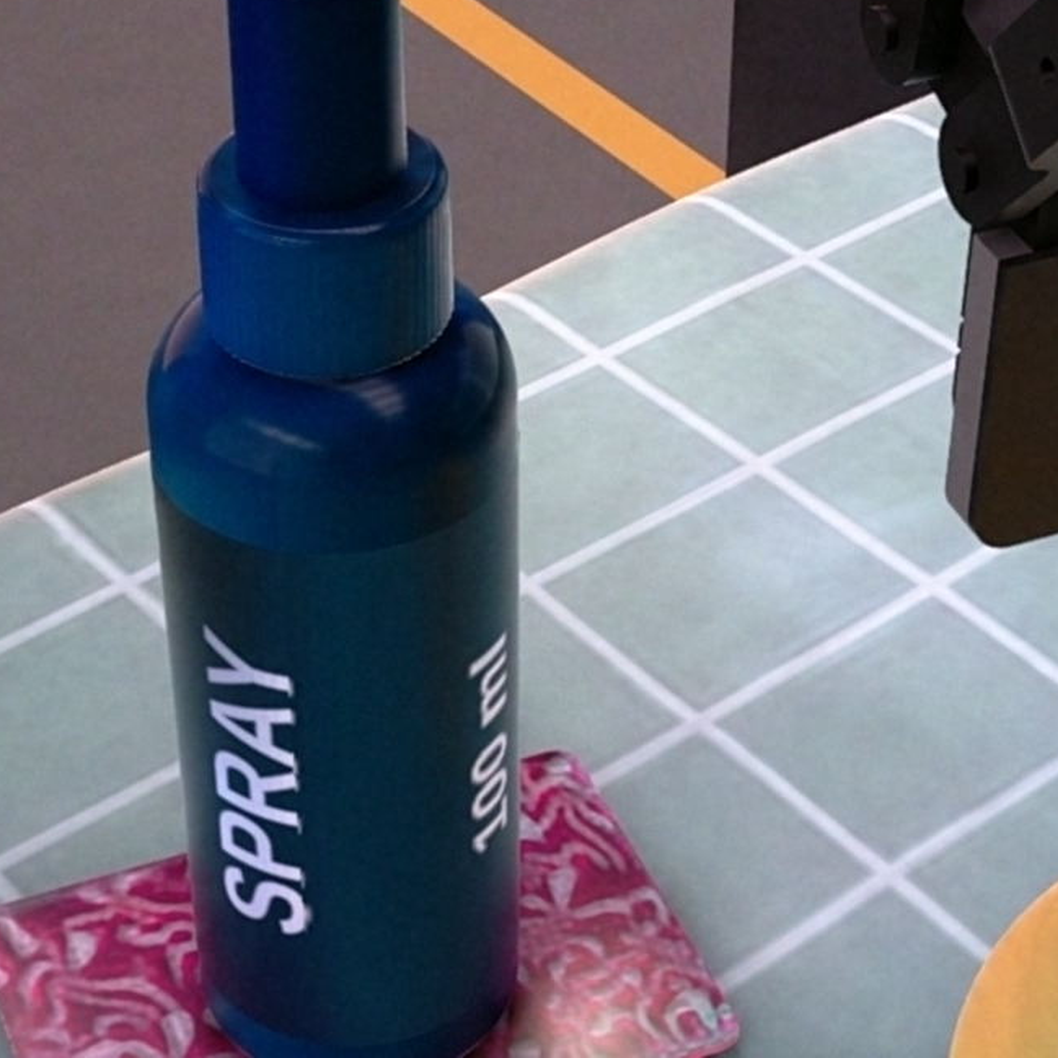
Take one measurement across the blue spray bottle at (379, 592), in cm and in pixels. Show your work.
Real size ≈ 4.0 cm
Edges: (163, 599), (519, 588)
Size in pixels = √((519 − 163)² + (599 − 588)²) = 356 px
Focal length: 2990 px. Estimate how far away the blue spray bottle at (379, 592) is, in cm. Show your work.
Depth = focal length × real size ÷ size in pixels = 2990 × 4.0 ÷ 356 = 33.6 cm
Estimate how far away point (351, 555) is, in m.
0.315
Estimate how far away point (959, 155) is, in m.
0.297
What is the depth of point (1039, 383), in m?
0.309
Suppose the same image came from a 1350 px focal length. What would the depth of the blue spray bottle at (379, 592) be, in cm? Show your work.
Depth = focal length × real size ÷ size in pixels = 1350 × 4.0 ÷ 356 = 15.2 cm
